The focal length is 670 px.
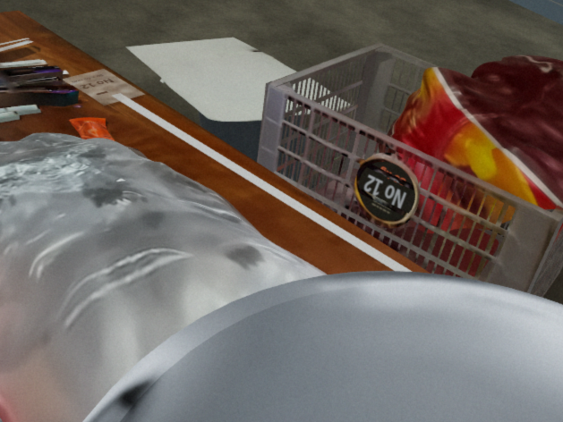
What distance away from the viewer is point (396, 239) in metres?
0.900

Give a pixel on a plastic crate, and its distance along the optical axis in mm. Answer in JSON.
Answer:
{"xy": [383, 195], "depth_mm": 886}

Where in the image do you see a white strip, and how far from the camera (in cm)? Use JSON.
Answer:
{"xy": [139, 108], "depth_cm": 63.2}

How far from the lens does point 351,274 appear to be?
0.999 feet

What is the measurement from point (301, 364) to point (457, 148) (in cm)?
57.4

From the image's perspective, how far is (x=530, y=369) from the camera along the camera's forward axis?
1.046 ft

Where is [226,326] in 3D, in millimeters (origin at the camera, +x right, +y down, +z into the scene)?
(-22, 45, 262)

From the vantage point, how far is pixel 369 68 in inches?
45.96

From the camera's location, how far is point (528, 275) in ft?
2.664

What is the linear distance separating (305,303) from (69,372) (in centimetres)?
12.4

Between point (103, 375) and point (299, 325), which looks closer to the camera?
point (299, 325)

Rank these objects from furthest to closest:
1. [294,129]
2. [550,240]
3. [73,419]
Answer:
[294,129], [550,240], [73,419]

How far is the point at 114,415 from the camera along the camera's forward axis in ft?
0.720

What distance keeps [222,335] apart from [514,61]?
0.751 meters

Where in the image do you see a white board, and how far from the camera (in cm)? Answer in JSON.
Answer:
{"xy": [223, 76], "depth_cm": 118.4}

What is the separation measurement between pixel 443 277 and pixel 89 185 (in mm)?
218

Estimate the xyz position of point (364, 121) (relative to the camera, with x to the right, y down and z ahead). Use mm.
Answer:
(154, -165, 1231)

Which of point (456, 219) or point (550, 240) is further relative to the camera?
point (456, 219)

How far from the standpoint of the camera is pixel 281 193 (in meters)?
0.562

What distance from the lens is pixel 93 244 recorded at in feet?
1.203
